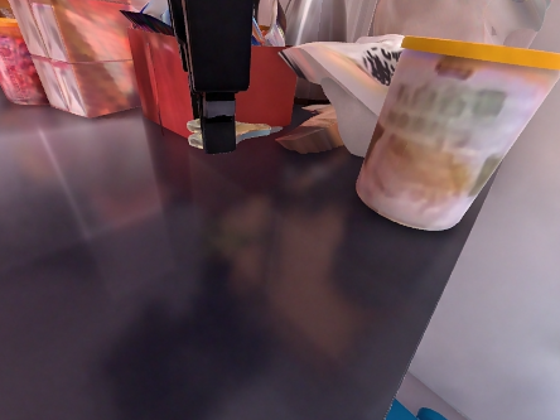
Operator: If you stretched a string from point column 232, row 90 straight to point column 555, row 73, how long would it be?
[a] 18.9 cm [b] 11.8 cm [c] 30.3 cm [d] 48.5 cm
Robot: a
Operator: Guess how far the yellow lid canister near column 444, row 143 is from the lens.
[a] 17.2 cm [b] 35.4 cm
Robot: a
Operator: Depth to point column 17, row 66, please.
[a] 3.0 cm [b] 14.2 cm [c] 6.5 cm [d] 31.0 cm
Robot: d
Operator: What's farther from the viewpoint: the yellow scissors near column 240, row 134 or point column 293, row 139?
[a] the yellow scissors near column 240, row 134 [b] point column 293, row 139
Robot: b
Operator: How far away from the viewer does point column 130, row 96 sit?
[a] 25.8 cm [b] 36.9 cm
Robot: b
Operator: Need the closer of point column 555, row 73 and point column 232, row 90 to the camera.
[a] point column 232, row 90 [b] point column 555, row 73
Robot: a
Operator: depth from camera for point column 460, row 18
[a] 17.7 cm [b] 50.1 cm [c] 29.8 cm
Robot: c
